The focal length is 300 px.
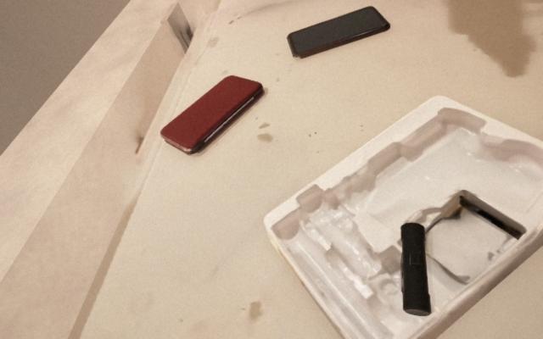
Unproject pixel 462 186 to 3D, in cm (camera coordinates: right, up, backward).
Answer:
(17.5, -1.6, -27.9)

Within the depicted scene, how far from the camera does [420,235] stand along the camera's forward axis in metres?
0.228

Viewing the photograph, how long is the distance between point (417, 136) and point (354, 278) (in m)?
0.158

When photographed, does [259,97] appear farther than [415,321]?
Yes

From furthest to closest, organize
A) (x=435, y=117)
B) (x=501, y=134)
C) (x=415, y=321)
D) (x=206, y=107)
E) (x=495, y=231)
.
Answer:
(x=206, y=107)
(x=435, y=117)
(x=501, y=134)
(x=495, y=231)
(x=415, y=321)

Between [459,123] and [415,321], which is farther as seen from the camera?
[459,123]

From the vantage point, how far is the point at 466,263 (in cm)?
23.9

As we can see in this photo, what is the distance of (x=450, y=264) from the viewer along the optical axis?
0.242 meters

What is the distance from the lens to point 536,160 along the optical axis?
263 millimetres

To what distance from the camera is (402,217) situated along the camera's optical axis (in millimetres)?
276

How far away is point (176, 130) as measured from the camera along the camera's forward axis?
17.23 inches

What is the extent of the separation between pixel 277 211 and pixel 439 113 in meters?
0.199

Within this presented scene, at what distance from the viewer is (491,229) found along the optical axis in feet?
0.819

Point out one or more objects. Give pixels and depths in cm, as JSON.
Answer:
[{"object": "black smartphone", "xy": [330, 31], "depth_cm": 51.4}, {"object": "dark red case", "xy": [214, 116], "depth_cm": 43.4}]

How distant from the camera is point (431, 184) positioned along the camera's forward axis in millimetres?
289

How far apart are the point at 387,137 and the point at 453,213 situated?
0.092 meters

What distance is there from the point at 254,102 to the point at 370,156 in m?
0.209

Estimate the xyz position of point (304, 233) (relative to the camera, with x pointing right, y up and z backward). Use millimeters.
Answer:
(30, -59, -279)
